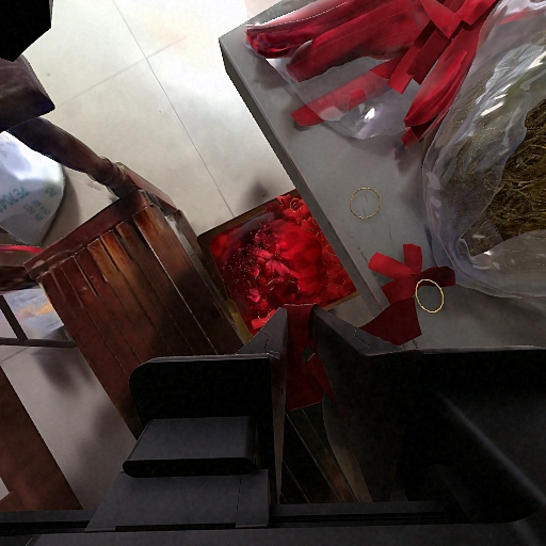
### How far does the hand have to reach forward to get level with the red ribbon seen at (426,61)?
10.5cm

### Verify: TCP axis passes within 4.3cm of the red bow seen at (395,270).
nope

### What's the camera depth reading for the red bow seen at (395,270)?
16.8cm

### can u tell if the red ribbon seen at (426,61) is left or right of gripper
right

### In the camera on the hand, the red ribbon seen at (426,61) is how much up or down from the gripper center line?
up 18.8cm

